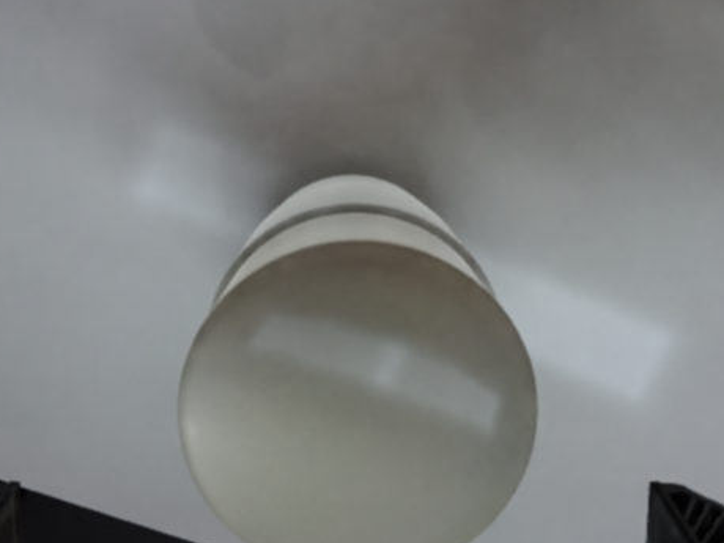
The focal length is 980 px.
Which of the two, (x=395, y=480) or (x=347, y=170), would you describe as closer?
(x=395, y=480)

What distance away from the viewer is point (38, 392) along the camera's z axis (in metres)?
0.365

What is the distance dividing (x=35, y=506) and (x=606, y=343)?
2.306 feet

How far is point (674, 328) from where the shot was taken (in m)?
0.364

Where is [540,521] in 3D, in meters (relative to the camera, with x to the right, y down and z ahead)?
(0.068, 0.096, 0.383)

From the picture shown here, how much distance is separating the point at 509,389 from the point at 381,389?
2.9 cm

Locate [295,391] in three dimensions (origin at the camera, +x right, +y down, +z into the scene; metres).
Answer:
(-0.015, 0.026, 0.219)

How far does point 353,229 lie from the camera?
0.760ft

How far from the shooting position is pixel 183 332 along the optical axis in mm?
360

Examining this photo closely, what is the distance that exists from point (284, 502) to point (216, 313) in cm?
4.7

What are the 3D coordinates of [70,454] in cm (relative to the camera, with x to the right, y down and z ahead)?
(-11.0, 6.9, 37.2)

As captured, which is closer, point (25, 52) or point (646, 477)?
point (25, 52)

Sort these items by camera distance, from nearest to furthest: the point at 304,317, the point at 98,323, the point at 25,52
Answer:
the point at 304,317
the point at 25,52
the point at 98,323

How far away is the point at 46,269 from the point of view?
0.353 m

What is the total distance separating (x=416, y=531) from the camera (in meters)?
0.230

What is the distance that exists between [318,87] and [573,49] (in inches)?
3.48

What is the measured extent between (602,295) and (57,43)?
21.2 centimetres

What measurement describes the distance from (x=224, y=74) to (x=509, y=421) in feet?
0.562

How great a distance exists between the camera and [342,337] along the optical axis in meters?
0.216

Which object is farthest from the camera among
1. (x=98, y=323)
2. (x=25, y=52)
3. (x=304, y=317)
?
(x=98, y=323)

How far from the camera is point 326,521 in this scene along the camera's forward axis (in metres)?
0.228

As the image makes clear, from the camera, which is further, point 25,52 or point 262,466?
point 25,52

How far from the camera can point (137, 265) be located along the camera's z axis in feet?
1.158
